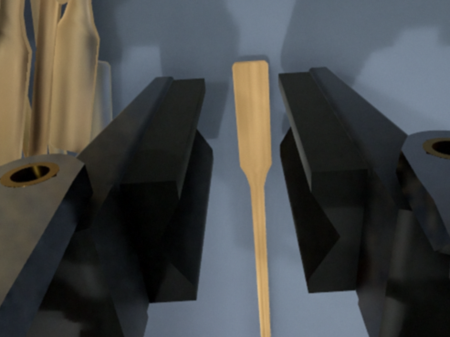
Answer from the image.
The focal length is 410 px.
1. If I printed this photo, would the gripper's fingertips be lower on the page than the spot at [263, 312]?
no
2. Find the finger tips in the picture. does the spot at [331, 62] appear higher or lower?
higher
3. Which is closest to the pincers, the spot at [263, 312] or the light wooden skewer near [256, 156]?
light wooden skewer near [256, 156]
